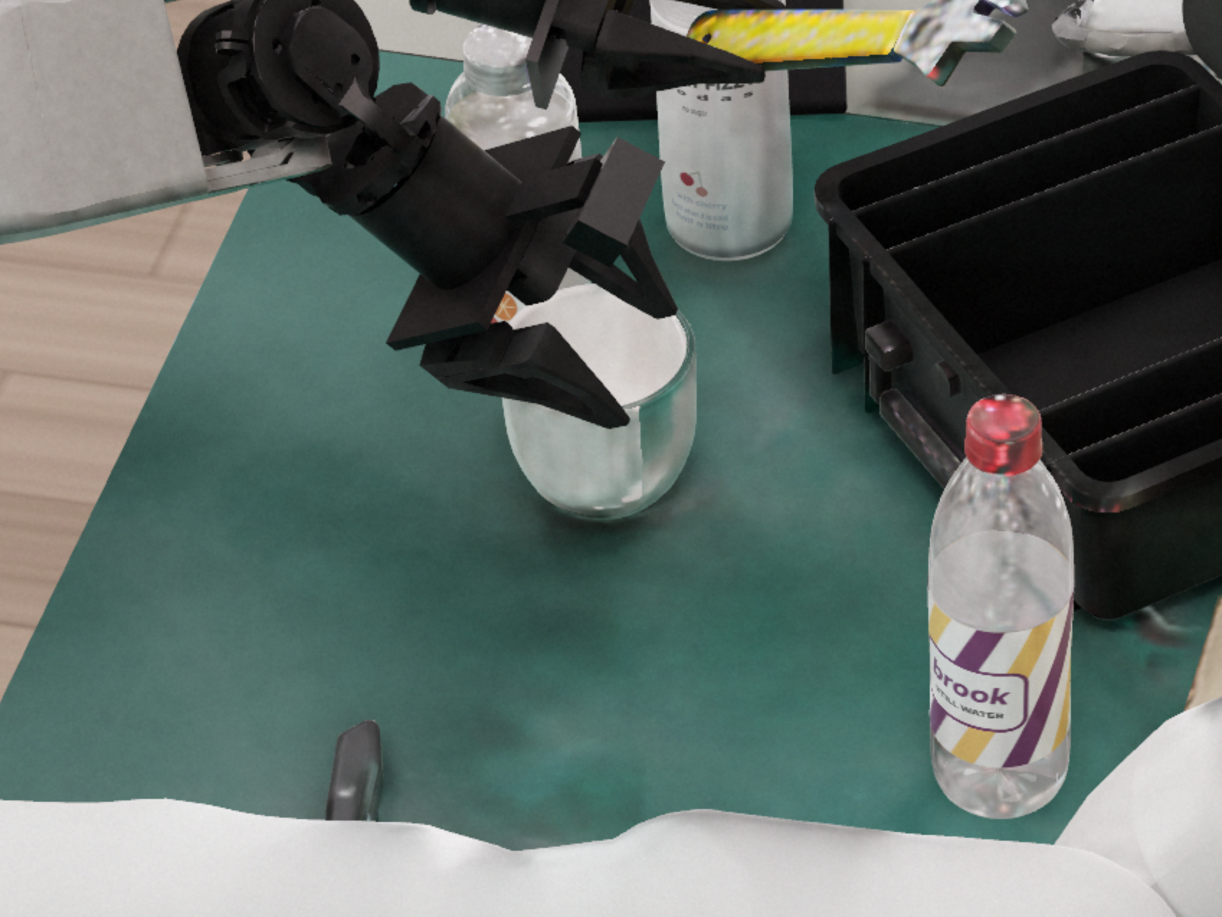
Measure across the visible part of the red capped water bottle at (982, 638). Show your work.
Real size ≈ 6.1 cm
Endpoints: (929, 638), (1070, 638)
Size in the image = 1070 − 929 = 141 px
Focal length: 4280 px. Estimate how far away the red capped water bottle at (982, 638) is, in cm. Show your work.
Depth = focal length × real size ÷ size in the image = 4280 × 6.1 ÷ 141 = 185.2 cm
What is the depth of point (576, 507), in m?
2.057
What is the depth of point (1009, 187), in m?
2.113
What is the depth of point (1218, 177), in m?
2.126
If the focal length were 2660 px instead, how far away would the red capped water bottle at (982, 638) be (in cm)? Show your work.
Depth = focal length × real size ÷ size in the image = 2660 × 6.1 ÷ 141 = 115.1 cm
